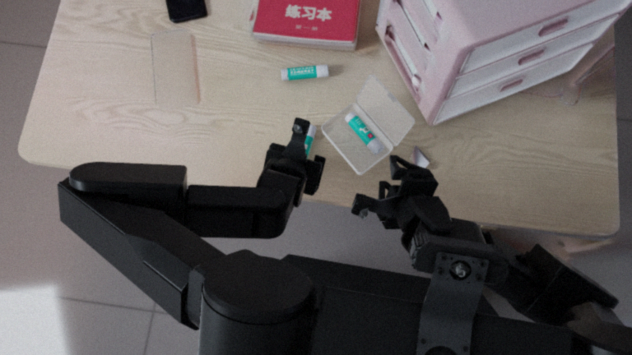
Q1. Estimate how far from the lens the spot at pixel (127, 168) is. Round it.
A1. Somewhere near 84 cm.

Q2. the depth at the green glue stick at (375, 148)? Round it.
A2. Somewhere near 109 cm.

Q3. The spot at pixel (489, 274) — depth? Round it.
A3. Close to 54 cm.

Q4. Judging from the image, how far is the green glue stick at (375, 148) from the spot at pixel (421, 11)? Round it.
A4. Just about 28 cm.

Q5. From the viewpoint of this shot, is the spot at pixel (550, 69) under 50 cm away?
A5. no

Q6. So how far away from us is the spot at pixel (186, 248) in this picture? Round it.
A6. Approximately 68 cm.

